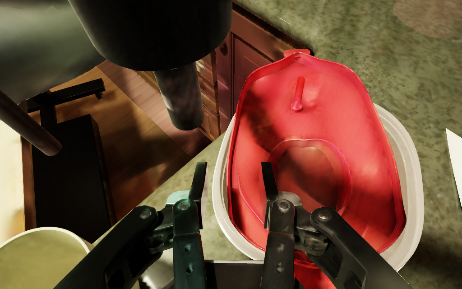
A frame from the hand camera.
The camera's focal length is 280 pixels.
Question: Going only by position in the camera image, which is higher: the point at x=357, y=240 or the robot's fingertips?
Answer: the robot's fingertips

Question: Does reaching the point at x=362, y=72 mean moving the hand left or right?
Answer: right

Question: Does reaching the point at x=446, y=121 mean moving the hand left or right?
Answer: right

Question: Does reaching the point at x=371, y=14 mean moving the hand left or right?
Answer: right

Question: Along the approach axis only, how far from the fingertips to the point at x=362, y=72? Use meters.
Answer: 0.245 m

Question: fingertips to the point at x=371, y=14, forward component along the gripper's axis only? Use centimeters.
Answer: 35.2 cm

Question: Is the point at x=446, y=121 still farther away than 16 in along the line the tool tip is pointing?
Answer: no

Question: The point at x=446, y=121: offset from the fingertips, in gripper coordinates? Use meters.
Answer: right by 0.272 m, down by 0.046 m, forward by 0.173 m

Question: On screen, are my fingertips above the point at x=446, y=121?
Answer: no

